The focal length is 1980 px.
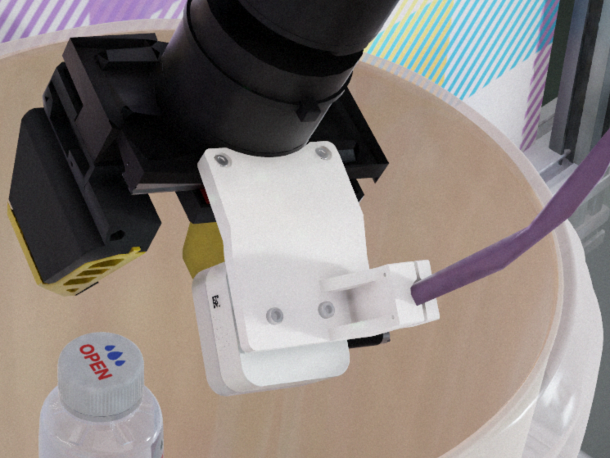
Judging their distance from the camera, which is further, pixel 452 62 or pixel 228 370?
pixel 452 62

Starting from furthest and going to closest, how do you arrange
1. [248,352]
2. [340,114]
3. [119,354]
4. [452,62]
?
[452,62] → [119,354] → [340,114] → [248,352]

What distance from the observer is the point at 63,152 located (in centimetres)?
67.1

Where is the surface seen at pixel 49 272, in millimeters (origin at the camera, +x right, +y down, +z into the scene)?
(-87, 15, 672)

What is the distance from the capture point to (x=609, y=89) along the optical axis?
1187 mm

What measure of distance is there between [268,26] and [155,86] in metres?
0.06

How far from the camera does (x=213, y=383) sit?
0.64 meters

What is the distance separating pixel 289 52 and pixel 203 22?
29 millimetres

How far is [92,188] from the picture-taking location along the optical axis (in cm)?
65.2

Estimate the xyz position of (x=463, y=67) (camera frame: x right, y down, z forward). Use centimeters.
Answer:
(8.9, -9.1, 111.7)

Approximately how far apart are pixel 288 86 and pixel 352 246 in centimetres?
5.9

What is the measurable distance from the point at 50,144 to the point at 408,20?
40.9 centimetres

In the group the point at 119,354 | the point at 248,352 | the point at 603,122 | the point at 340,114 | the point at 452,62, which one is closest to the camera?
the point at 248,352

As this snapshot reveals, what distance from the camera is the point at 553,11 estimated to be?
1168mm

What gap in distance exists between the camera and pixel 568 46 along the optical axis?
1.18 metres

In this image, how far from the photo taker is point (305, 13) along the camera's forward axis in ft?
1.98

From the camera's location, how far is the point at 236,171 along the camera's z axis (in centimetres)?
63.9

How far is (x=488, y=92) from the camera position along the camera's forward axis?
115.5 centimetres

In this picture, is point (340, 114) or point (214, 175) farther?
point (340, 114)

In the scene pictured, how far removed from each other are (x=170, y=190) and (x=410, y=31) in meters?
0.43

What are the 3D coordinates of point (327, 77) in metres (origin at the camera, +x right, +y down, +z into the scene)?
(0.007, -0.048, 0.626)

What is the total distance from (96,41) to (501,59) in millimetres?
521

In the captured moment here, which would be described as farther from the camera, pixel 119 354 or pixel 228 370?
pixel 119 354
